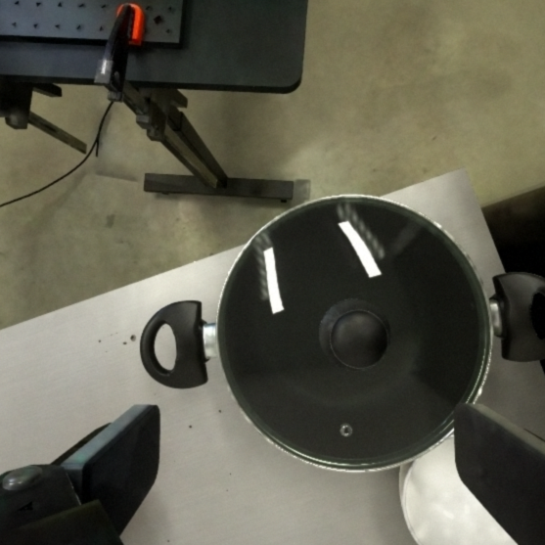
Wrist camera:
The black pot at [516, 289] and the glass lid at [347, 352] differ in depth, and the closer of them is the glass lid.
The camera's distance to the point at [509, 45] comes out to 50.8 inches.
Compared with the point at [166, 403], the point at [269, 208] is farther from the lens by 35.9 inches.
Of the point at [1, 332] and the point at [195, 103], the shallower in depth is the point at [1, 332].
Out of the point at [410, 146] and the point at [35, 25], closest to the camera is the point at [35, 25].
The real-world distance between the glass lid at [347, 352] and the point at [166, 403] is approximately 10.7 inches.
